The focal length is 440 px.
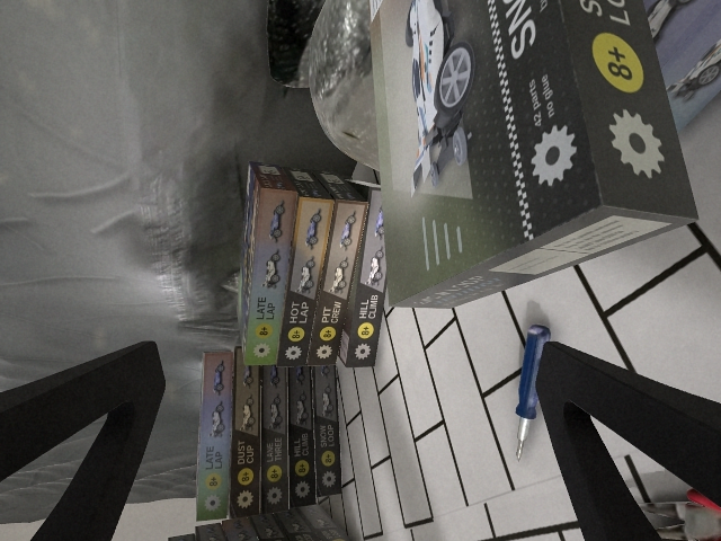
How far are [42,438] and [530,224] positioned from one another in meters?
0.133

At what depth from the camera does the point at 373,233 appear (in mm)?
521

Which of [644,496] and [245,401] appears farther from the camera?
[245,401]

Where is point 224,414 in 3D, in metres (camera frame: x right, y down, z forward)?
(-0.195, 0.206, 0.637)

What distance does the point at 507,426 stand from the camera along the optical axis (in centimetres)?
33.5

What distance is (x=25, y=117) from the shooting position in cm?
50.2

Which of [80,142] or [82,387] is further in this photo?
[80,142]

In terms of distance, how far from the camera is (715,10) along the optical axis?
6.83 inches

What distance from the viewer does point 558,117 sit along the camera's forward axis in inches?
5.22

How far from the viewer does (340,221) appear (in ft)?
1.645

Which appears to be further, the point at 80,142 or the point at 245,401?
the point at 245,401

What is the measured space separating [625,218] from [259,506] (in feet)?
2.069

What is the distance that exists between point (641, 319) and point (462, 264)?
0.431 feet

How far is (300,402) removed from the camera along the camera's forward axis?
679mm

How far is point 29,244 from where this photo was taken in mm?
671

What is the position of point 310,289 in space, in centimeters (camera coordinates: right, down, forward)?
(-6.0, 2.2, 52.9)

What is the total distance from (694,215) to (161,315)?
37.02 inches

